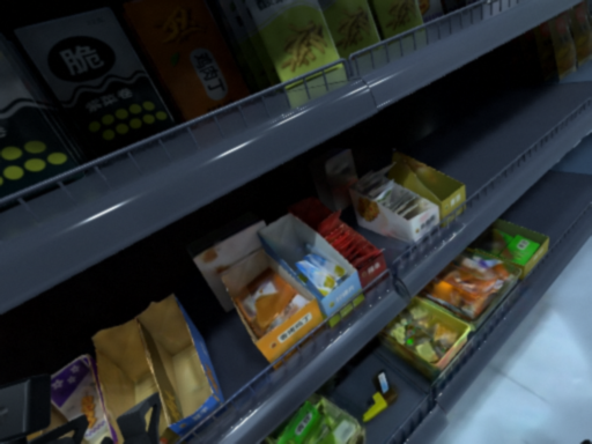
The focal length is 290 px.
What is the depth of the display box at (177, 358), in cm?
49.8
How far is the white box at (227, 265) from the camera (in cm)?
58.0
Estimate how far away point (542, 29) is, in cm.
115.3
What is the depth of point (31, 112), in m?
0.391
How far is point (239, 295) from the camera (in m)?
0.598
